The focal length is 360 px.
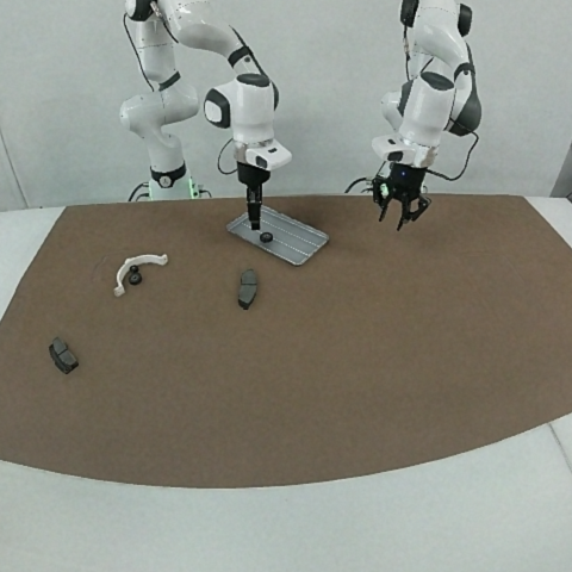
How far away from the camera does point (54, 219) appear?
38.10 inches

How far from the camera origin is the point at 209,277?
80.7cm

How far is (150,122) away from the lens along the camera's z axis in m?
0.92

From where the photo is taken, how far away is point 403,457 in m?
0.51

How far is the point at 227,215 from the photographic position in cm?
98.2

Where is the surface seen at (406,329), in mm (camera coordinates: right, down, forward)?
(241, 92, 699)

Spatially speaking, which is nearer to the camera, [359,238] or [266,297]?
[266,297]

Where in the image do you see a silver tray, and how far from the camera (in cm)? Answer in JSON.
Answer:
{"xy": [296, 248], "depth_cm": 87.5}

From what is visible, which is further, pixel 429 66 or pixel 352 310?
pixel 429 66

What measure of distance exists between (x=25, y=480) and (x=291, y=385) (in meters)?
0.51

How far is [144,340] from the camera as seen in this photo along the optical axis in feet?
2.22

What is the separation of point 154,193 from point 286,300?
0.67 m

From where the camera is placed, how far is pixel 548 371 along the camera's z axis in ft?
1.96

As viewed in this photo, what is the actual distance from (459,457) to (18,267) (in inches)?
43.40

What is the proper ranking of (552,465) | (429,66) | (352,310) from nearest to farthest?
1. (552,465)
2. (352,310)
3. (429,66)

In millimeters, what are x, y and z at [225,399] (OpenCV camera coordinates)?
(-105, 195, 594)

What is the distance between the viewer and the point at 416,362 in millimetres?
641

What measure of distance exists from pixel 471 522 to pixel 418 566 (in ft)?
0.35
